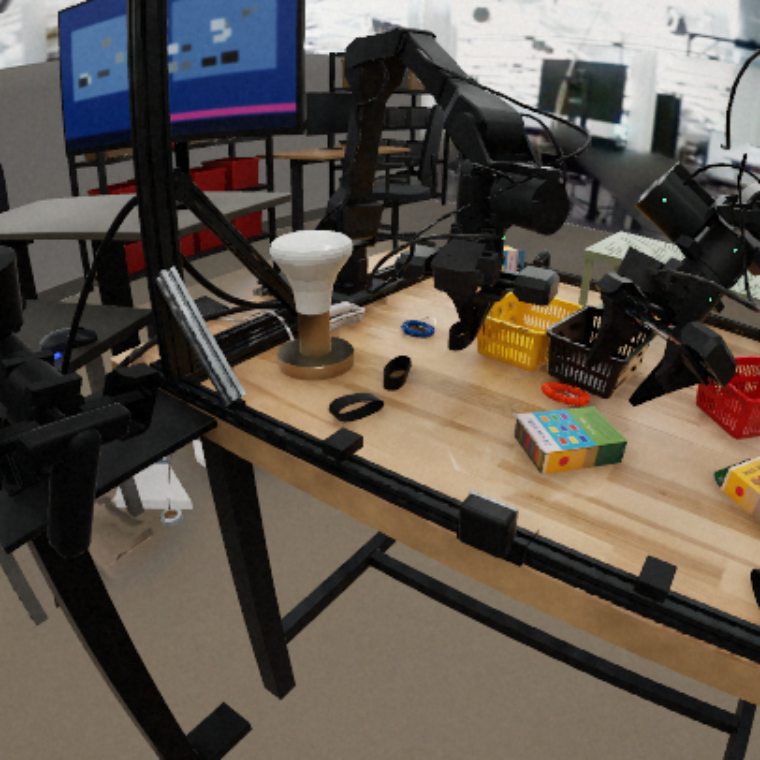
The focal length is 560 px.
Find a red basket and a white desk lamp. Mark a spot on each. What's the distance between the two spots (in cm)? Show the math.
Red basket: at (745, 420), depth ≈ 57.8 cm
White desk lamp: at (313, 257), depth ≈ 59.9 cm
Gap across the image ≈ 53.4 cm
Depth gap = 59.9 - 57.8 = 2.1 cm
Straight-line distance = sqrt(gap across the image^2 + depth gap^2) = sqrt(53.4^2 + 2.1^2) = 53.4 cm
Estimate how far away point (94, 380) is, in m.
1.275
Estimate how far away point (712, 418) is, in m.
0.635
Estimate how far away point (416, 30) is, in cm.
55.9
